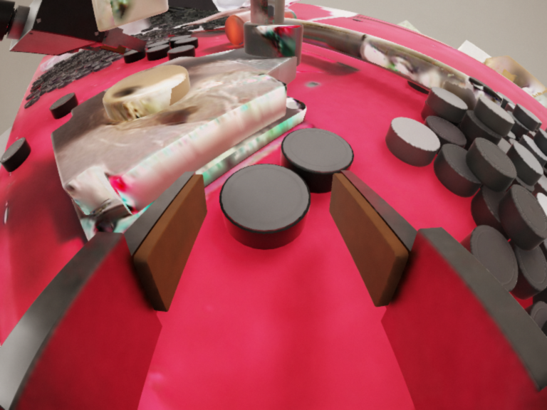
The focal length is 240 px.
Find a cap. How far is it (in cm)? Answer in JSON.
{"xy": [274, 207], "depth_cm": 8.5}
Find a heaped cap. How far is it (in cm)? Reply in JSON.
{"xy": [481, 156], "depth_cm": 9.4}
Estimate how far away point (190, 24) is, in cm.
33.4
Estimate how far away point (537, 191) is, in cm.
10.9
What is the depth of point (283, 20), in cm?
14.1
